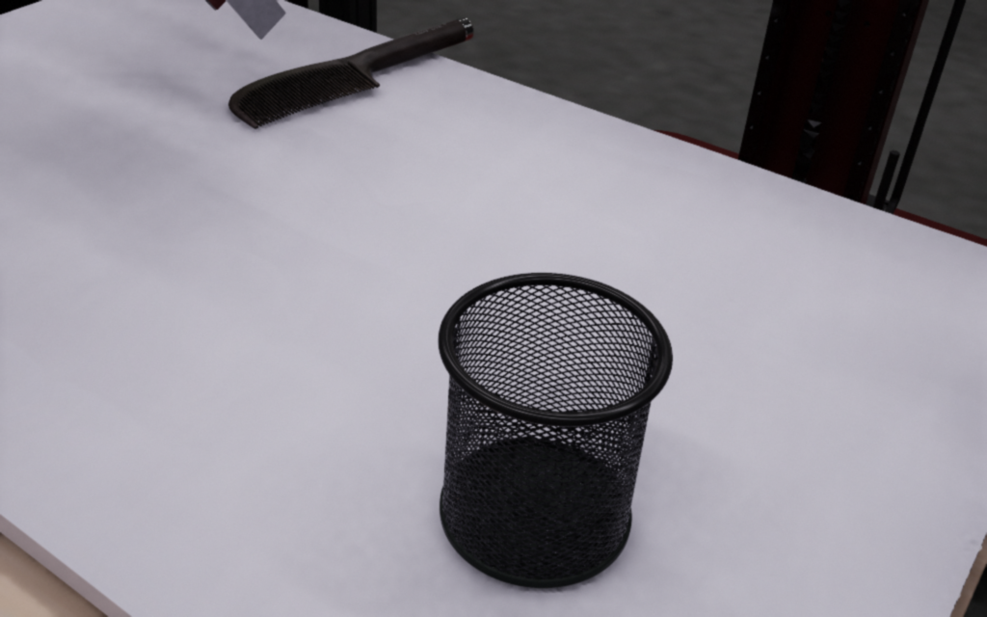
Query: need width of the black mesh cup
Use cm. Round it. Spell it out.
Result: Eight centimetres.
Query: From the image, estimate how long the black mesh cup really is. Use cm. Round it. Spell it out.
Result: Thirteen centimetres.
Query: Give me the depth of the dark brown comb. Use cm. Round it. Spell it out.
Result: Eighty-one centimetres.
